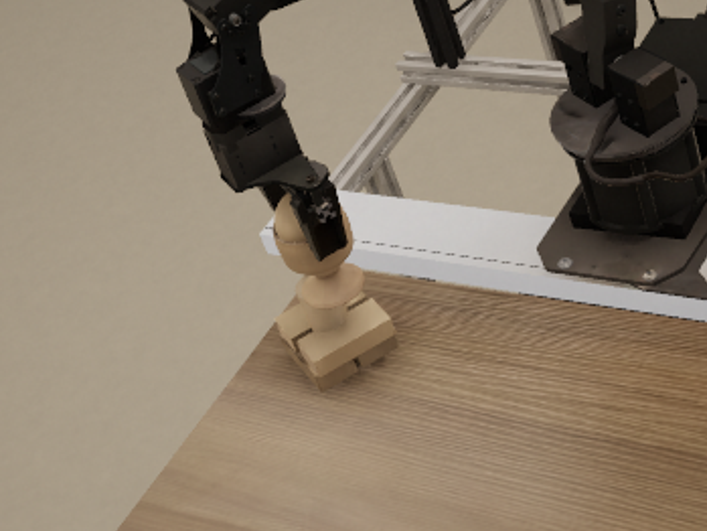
Prompt: What's the camera's distance to the spot at <193, 21>, in centimeters? Just the number.
Response: 108.9

Prompt: i need the depth for the wooden block at <296, 323>
Report lengths in centimeters. Just the number.
Response: 127.0

Prompt: What is the distance between the spot at <444, 331> and the wooden block at <296, 323>, measured point to point, in centimeters? Just the number.
Response: 10.1

Prompt: How far back from the lens is the spot at <444, 331>, in centimeters? Just the number.
Response: 126.2

Prompt: the depth at the spot at <201, 432>, in centimeters? Just the number.
Response: 126.1

Prompt: From the camera's point of view, is the spot at <205, 118> more than 200 centimeters away?
Response: No

Prompt: How far is the spot at <193, 21> from the spot at <201, 432>, in centimeters? Just the number.
Response: 31.0

